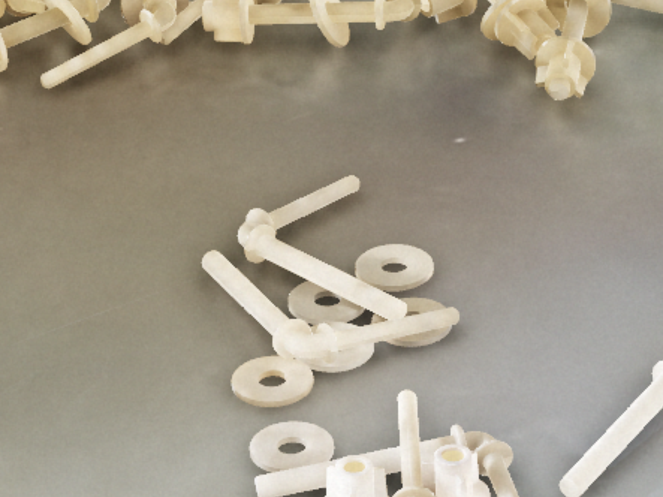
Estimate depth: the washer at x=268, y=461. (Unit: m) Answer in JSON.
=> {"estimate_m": 1.26}
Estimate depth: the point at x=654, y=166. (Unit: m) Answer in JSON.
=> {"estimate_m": 1.42}
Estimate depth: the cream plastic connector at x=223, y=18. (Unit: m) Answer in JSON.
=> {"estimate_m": 1.50}
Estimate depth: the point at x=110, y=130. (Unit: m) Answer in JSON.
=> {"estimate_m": 1.46}
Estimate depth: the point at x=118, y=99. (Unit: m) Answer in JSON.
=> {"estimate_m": 1.48}
